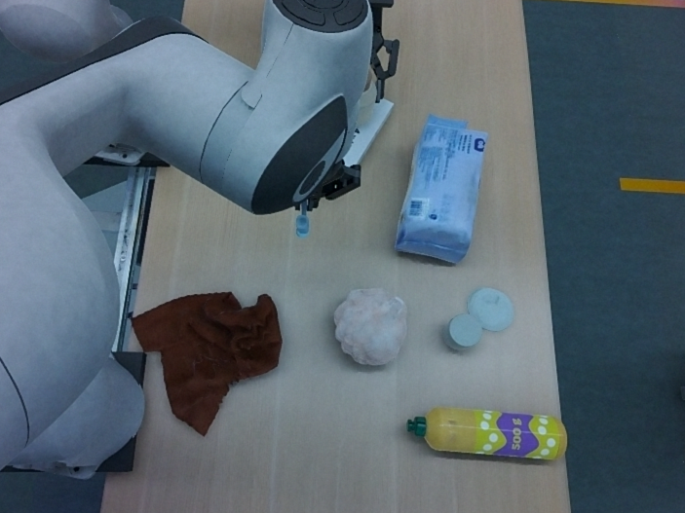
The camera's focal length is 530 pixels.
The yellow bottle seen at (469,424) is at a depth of 0.776 metres.
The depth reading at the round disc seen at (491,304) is 0.900 metres.
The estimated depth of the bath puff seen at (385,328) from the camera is 0.800 metres.
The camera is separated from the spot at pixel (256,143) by 0.361 metres.
